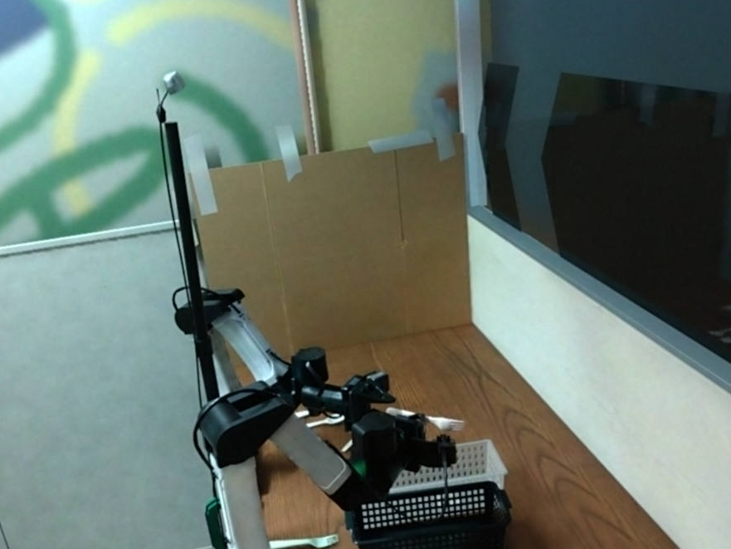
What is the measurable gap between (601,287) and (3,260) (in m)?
1.55

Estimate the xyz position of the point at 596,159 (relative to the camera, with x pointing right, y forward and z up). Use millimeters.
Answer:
(461, 1434, 230)

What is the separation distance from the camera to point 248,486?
3.468 feet

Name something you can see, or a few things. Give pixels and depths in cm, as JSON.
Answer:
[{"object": "dark plastic container", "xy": [442, 547], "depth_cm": 129.1}]

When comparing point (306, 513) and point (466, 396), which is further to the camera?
point (466, 396)

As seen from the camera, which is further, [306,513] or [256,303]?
[256,303]

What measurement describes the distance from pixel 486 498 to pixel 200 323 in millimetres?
655

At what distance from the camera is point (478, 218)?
206.3 centimetres

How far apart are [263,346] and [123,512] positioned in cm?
115.9

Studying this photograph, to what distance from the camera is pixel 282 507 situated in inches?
59.38

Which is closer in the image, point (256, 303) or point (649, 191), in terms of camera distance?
point (649, 191)

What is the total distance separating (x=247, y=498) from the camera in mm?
1063

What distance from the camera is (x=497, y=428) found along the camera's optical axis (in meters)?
1.72

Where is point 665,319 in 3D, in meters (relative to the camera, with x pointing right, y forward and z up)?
(0.538, 1.294, -0.081)

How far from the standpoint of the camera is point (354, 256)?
2120 mm

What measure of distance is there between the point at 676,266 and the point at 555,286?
0.42 metres

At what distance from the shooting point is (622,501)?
4.705ft

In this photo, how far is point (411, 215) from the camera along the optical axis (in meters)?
2.12
